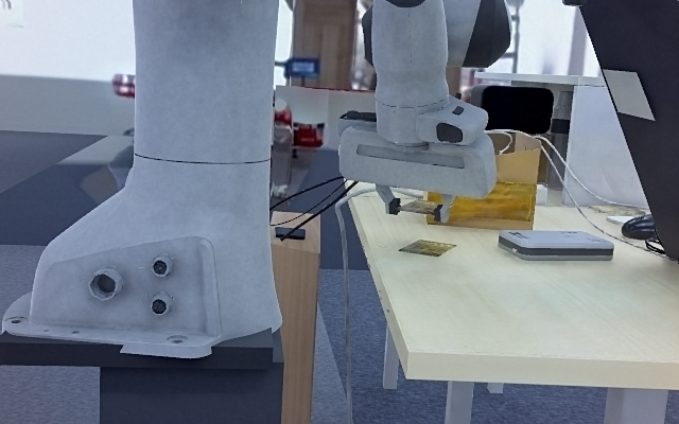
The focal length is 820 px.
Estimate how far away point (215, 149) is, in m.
0.617
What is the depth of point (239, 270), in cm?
63.6
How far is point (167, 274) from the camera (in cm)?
60.8
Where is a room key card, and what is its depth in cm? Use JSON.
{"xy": [423, 205], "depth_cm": 109.1}
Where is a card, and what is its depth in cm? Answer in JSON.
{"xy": [415, 248], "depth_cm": 105.7}
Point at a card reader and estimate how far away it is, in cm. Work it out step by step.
Location: (517, 242)
Edges: (497, 244), (614, 247)
Apparent span = sqrt((614 - 497)^2 + (247 - 244)^2) = 117 px
Actual span: about 14.8 cm
Distance = focal length * actual span / apparent span = 820 * 14.8 / 117 = 103.7 cm
